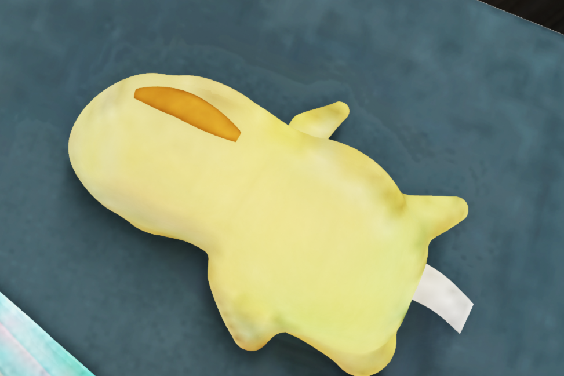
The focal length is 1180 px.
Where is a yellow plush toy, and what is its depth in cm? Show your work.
Pixel: (247, 190)
Edge pixels: (117, 82), (404, 316)
Span in the image = √((404 − 117)² + (316 − 82)²) = 370 px
Real span ≈ 19.0 cm
Depth = focal length × real span / span in the image = 1180 × 19.0 / 370 = 60.6 cm
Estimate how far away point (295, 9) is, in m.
0.728
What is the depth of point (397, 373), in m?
0.674
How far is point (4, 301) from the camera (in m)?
0.624
